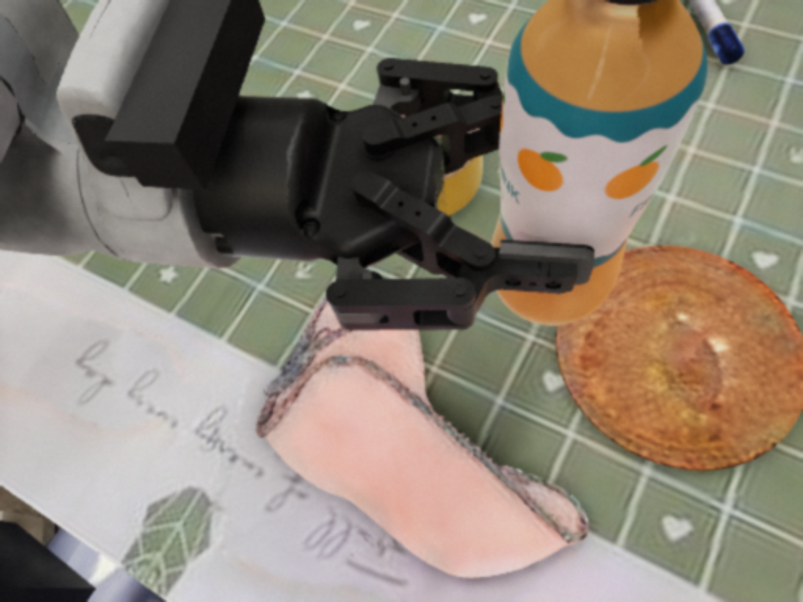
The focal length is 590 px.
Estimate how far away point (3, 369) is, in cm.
43.4
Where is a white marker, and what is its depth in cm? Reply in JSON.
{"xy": [709, 19], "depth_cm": 49.6}
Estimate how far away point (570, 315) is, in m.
0.294
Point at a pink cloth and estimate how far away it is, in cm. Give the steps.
Pixel: (411, 458)
Endpoints: (291, 356), (566, 546)
Span in pixels = √((566 - 291)² + (546 - 356)²) = 334 px
True span ≈ 20.6 cm
Distance from the camera = focal length × true span / span in pixels = 590 × 20.6 / 334 = 36.4 cm
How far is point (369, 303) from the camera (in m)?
0.232
